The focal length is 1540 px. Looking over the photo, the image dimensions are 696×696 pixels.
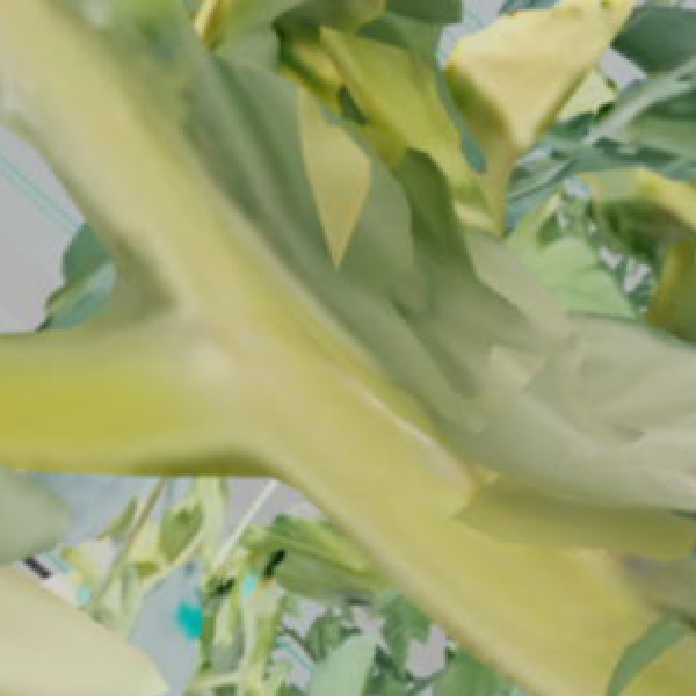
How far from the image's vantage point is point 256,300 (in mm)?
149

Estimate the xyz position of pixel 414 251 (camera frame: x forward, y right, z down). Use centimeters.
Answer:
(16.7, 0.7, -1.0)

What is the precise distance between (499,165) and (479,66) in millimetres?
15

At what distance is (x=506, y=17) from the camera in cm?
21.6

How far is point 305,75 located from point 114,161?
44 millimetres

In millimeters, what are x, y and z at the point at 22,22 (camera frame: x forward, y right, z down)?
(148, -30, -30)

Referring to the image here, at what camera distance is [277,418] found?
14.8cm

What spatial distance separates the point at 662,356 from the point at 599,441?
0.012m

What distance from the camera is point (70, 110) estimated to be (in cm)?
14.7

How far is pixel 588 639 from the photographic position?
0.156 metres

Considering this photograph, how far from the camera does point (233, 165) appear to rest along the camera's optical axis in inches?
6.01

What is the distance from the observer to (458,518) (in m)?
0.153

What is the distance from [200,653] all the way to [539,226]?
21.5cm

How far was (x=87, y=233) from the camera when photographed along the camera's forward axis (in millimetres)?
228

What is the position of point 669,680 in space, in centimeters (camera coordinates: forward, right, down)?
(15.7, 3.4, 3.5)

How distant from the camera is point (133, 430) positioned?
0.470ft
